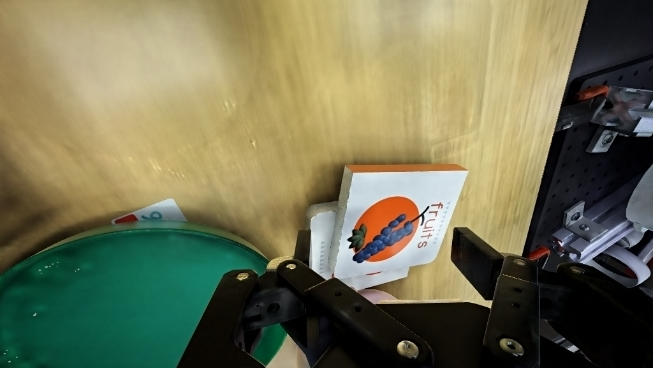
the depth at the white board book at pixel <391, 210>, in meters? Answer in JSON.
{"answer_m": 0.203}
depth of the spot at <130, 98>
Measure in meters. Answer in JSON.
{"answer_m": 0.140}
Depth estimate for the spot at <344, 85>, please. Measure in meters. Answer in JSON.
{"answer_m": 0.177}
